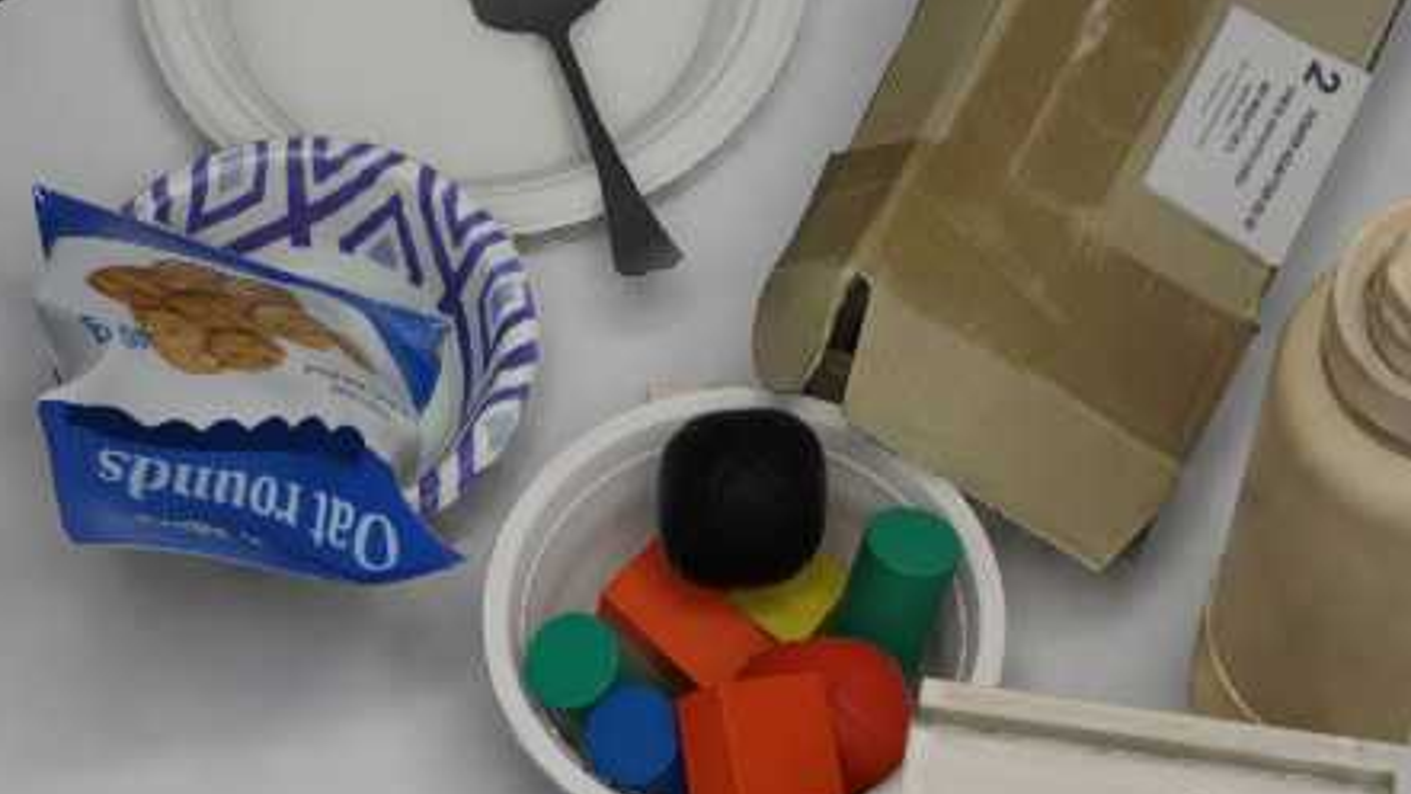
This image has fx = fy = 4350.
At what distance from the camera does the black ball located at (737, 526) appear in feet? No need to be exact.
~4 feet
